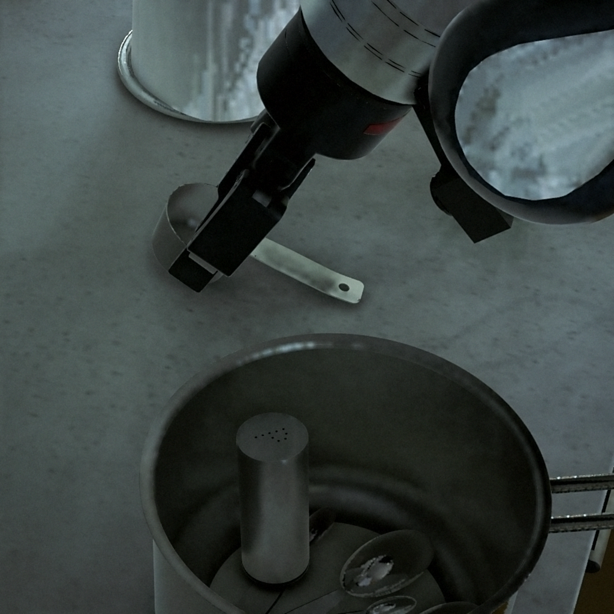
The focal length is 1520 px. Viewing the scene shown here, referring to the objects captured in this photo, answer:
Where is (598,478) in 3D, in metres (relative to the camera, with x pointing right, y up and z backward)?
(0.125, -0.074, -0.651)

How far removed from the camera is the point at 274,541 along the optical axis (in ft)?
2.267

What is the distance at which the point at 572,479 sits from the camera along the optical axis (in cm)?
65.2

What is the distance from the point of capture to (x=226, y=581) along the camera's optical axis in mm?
714

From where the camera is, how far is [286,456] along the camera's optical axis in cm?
66.2

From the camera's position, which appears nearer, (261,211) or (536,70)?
(536,70)

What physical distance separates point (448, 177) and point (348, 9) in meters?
0.093

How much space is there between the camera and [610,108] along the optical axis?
565mm

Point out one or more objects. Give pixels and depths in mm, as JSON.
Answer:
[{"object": "spoons", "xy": [392, 573], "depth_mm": 713}, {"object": "metal cylinder", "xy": [262, 448], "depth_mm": 666}]

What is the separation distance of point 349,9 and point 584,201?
6.57 inches

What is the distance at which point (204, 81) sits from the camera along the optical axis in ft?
3.149

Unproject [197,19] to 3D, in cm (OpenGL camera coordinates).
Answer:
(-6.7, 17.7, -93.5)

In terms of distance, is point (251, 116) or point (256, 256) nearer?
point (256, 256)

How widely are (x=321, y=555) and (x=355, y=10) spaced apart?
0.258 metres

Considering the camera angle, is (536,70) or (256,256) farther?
(256,256)

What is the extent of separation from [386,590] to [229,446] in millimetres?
100

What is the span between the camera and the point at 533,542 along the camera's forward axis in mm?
616

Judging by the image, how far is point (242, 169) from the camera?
2.605 ft
